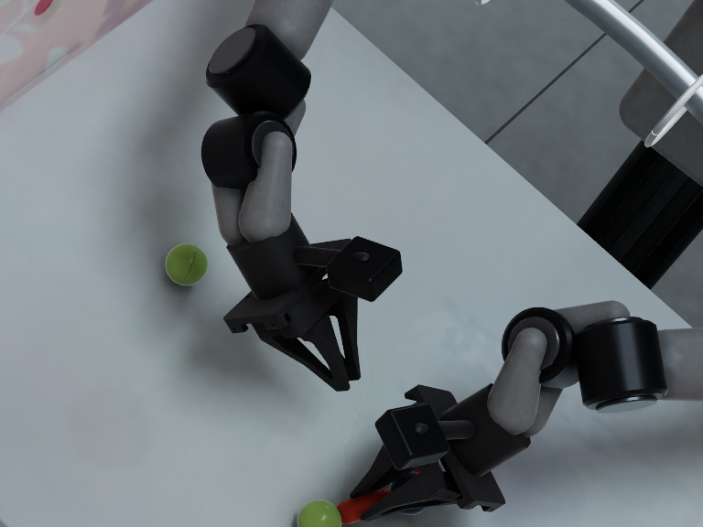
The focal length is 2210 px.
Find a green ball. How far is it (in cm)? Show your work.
Location: (184, 259)
Edges: (165, 264), (207, 264)
Apparent span = 207 - 165 = 42 px
Real span ≈ 3.4 cm
Depth = focal length * real span / apparent span = 2210 * 3.4 / 42 = 178.9 cm
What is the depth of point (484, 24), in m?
3.11
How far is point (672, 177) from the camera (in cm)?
214.3
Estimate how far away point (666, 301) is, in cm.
295.8
